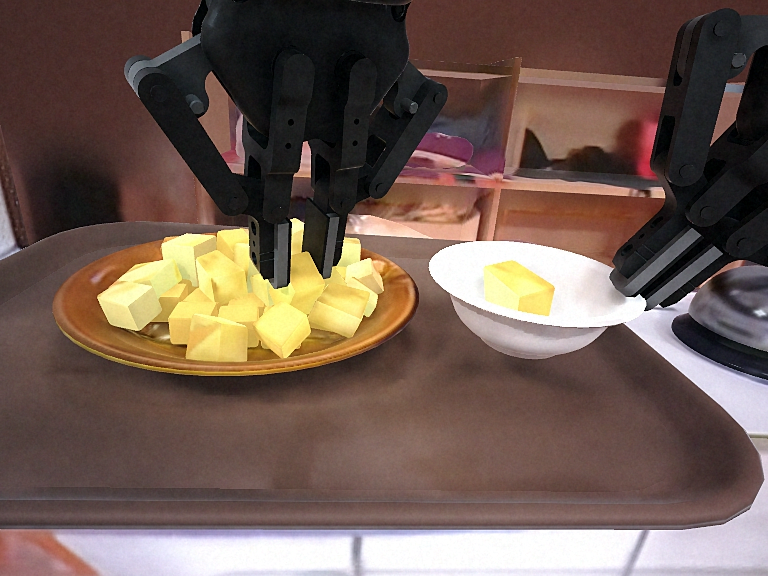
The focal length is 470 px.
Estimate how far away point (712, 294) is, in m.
0.306
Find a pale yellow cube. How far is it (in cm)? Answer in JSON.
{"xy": [282, 329], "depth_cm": 21.9}
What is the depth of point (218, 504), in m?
0.146
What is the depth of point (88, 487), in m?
0.163
